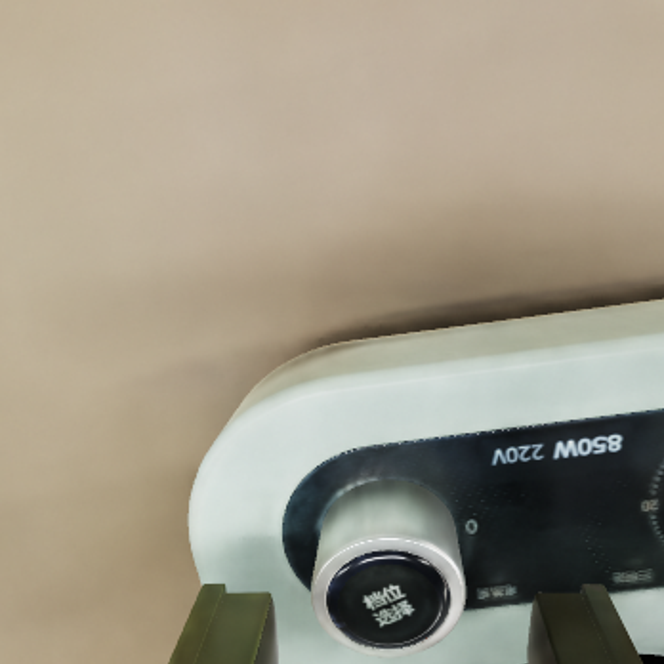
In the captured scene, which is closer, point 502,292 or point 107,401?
point 502,292

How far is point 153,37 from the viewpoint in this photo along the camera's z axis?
151 millimetres

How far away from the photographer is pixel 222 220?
0.16 m

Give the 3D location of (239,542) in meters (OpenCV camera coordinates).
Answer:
(-0.021, 0.052, 0.135)

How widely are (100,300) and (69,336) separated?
0.02 meters

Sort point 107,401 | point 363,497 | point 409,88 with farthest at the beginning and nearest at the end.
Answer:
point 107,401 → point 409,88 → point 363,497

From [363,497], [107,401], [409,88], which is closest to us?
[363,497]

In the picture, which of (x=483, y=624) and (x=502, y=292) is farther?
(x=502, y=292)

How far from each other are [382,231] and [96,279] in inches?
3.53

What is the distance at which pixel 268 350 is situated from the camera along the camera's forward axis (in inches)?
6.92

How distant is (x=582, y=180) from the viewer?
14.8 cm

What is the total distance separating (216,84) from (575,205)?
0.356 ft

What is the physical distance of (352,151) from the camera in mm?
154

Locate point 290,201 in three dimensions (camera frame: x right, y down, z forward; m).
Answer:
(-0.011, -0.039, 0.160)

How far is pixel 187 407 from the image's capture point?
185 mm

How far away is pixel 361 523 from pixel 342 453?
0.71 inches

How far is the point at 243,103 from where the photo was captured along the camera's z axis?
0.503ft

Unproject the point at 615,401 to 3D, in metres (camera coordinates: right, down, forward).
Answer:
(0.064, 0.016, 0.113)

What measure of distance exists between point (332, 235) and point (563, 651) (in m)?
0.12

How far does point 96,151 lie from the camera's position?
0.16 meters

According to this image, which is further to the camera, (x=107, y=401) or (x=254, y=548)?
(x=107, y=401)

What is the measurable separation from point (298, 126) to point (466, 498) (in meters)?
0.11

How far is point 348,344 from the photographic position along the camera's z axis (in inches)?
5.64
